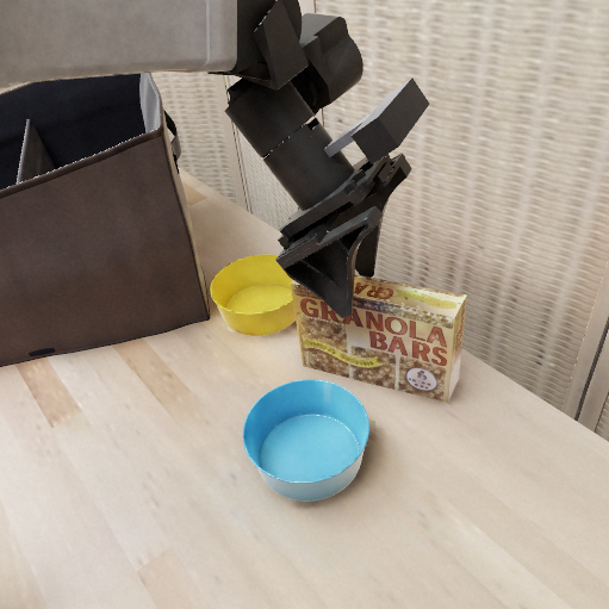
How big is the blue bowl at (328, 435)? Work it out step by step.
Physical size ≈ 11.6 cm
Edges: (259, 471), (362, 403)
Size in the image = √((362 − 259)² + (471 − 403)²) = 123 px
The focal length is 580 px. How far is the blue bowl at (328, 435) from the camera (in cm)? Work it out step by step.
Depth = focal length × physical size ÷ size in the image = 580 × 11.6 ÷ 123 = 54.7 cm
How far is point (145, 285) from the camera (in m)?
0.665
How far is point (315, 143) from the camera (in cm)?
46.2
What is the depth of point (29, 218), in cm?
58.3
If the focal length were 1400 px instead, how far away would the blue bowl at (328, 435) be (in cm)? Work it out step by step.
Depth = focal length × physical size ÷ size in the image = 1400 × 11.6 ÷ 123 = 132.0 cm
